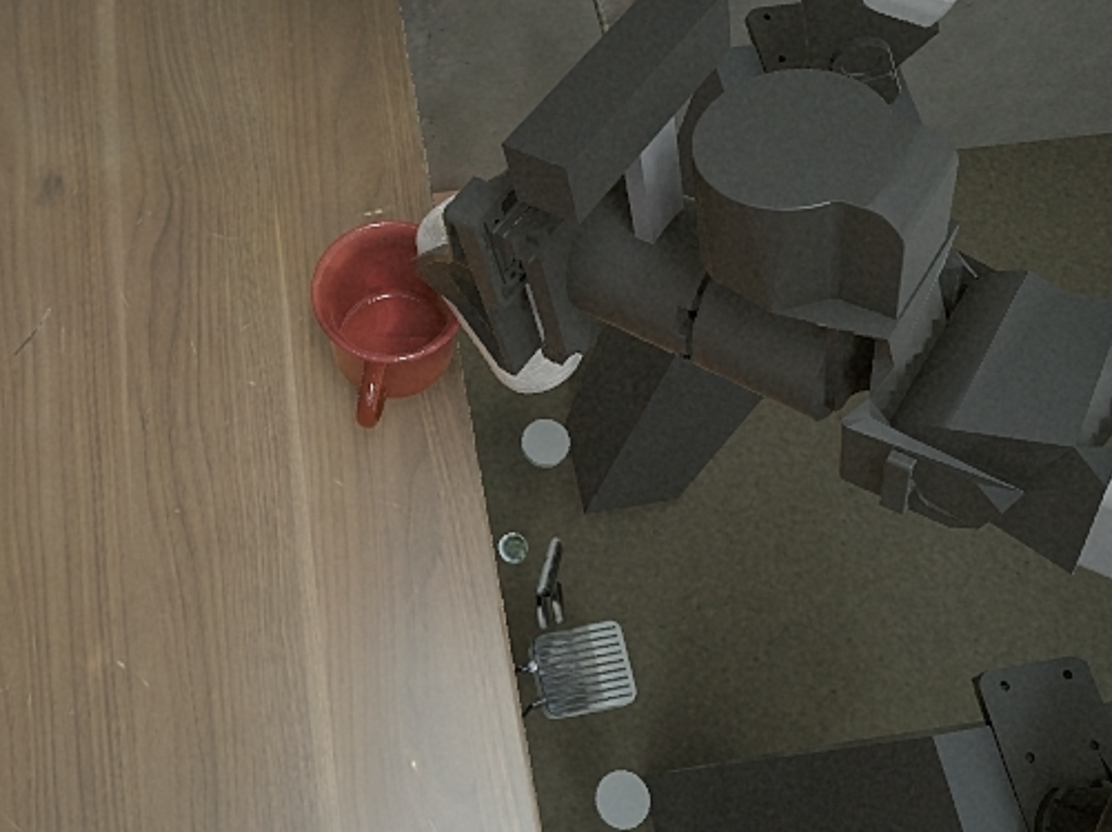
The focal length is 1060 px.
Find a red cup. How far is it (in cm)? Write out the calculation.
Position in the image: (416, 329)
Opposite edges: (352, 229), (417, 394)
Apparent size = √((417 - 352)² + (394 - 229)²) = 177 px
Physical size ≈ 11.4 cm
Depth = focal length × physical size / apparent size = 1060 × 11.4 / 177 = 68.3 cm
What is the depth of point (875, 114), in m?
0.305
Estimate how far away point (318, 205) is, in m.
0.743
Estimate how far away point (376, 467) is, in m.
0.670
